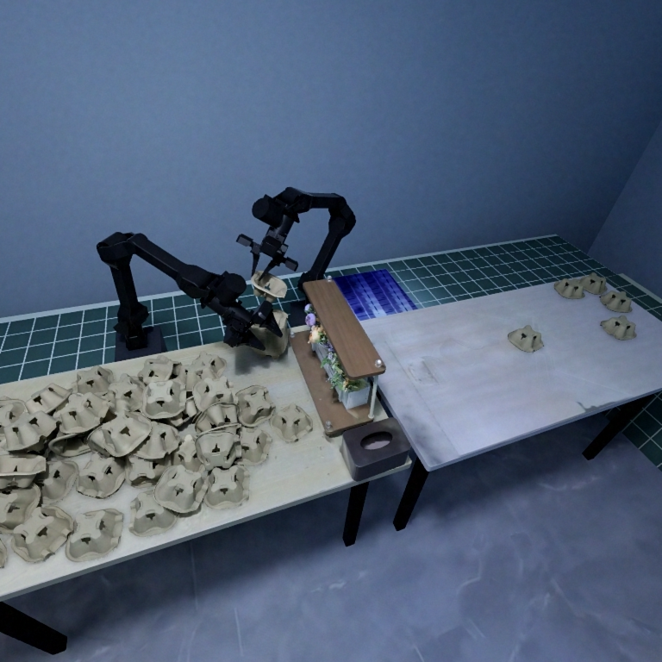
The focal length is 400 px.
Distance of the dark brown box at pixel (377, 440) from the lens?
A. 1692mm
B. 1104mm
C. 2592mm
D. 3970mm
B.
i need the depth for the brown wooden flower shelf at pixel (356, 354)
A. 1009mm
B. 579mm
A.
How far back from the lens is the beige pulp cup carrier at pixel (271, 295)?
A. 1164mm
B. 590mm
A.
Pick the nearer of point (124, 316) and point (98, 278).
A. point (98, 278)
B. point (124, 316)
B.
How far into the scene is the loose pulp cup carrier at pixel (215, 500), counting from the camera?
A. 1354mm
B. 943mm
B.
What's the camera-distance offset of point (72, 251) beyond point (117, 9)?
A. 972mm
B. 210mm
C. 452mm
C.
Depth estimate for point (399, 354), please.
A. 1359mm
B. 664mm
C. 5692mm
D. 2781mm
A.
